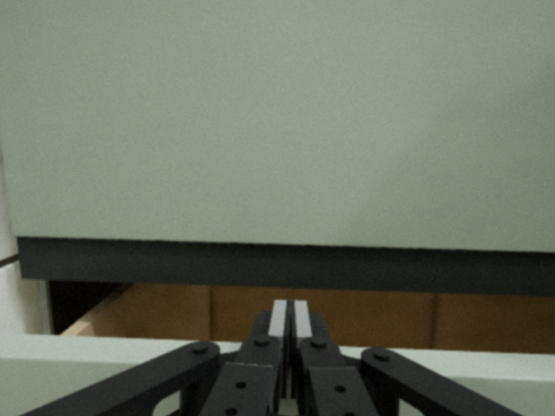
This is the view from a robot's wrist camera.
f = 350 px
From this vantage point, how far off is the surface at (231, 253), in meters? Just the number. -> 0.218
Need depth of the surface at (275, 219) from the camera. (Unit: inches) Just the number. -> 8.2
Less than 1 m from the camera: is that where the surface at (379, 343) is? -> yes
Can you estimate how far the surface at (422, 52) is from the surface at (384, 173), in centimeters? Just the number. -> 6.7
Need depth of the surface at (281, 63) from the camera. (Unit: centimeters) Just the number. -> 19.3
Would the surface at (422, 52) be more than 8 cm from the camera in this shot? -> yes
